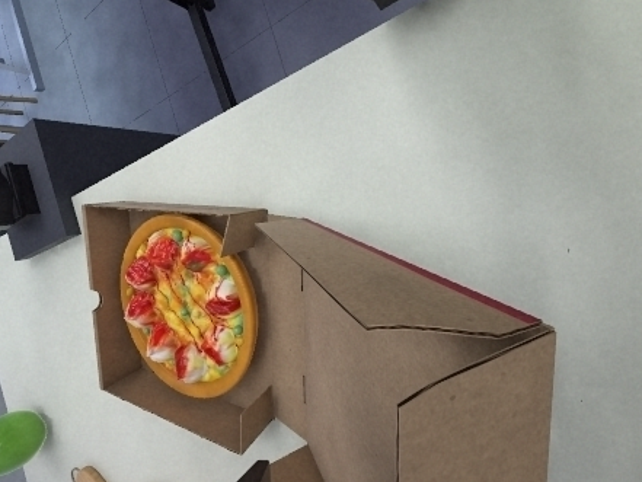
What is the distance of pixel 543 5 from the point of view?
0.138 metres

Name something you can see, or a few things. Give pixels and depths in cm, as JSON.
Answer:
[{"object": "green pear", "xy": [9, 434], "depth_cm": 48.2}, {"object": "pizza", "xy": [189, 345], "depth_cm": 29.8}]

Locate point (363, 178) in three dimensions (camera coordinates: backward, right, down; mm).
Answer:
(-206, 30, -45)

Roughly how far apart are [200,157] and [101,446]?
0.412 metres

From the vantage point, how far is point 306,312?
0.233 metres

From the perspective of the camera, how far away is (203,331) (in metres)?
0.287

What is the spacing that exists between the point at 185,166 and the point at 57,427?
46.5 centimetres

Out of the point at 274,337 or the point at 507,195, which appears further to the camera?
the point at 274,337

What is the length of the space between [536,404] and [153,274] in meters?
0.306

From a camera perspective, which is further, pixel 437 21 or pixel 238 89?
pixel 238 89

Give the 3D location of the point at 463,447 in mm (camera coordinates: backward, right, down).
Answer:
(-63, 28, 39)

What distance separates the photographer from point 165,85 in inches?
54.19

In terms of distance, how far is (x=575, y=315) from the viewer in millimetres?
164

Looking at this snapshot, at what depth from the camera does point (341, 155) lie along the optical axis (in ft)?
0.690

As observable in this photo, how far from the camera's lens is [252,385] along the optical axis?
11.61 inches

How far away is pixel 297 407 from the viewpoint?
26.3cm

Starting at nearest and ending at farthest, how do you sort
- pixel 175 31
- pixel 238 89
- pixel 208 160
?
pixel 208 160 < pixel 238 89 < pixel 175 31

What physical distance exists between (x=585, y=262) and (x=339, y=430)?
16.5 cm
